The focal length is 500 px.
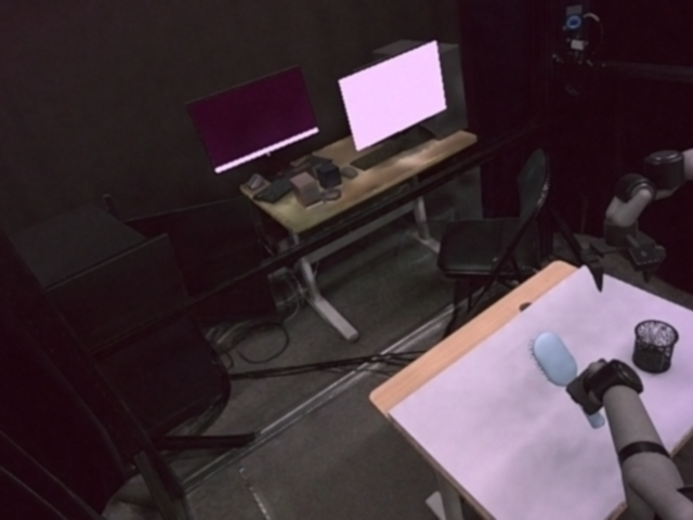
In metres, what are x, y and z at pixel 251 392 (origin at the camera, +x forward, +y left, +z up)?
(2.313, 0.434, -0.610)

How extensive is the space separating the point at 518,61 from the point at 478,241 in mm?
790

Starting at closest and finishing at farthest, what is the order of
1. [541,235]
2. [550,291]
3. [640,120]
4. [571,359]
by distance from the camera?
[571,359] < [550,291] < [640,120] < [541,235]

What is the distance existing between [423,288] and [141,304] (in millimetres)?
1398

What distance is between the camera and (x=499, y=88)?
2198 mm

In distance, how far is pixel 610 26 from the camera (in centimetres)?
197.3

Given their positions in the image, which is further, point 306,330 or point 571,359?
point 306,330

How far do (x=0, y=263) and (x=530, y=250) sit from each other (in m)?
1.790

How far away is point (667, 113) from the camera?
1.894 meters

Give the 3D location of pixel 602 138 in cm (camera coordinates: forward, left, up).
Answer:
(224.5, -115.9, 55.0)

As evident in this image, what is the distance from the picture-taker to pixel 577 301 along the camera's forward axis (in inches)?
56.95

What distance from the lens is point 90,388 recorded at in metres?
1.538

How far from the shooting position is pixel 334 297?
2.746 meters

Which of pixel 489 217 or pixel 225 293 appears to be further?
pixel 489 217

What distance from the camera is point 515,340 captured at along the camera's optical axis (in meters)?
1.382

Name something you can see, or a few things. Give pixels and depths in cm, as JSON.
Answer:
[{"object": "black mesh cup", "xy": [659, 362], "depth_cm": 117.4}, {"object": "folding chair", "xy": [475, 242], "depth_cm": 215.1}, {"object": "light blue hairbrush", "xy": [547, 342], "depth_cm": 103.3}]

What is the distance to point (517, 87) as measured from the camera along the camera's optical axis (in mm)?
2207

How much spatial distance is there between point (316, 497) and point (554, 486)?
103.2 centimetres
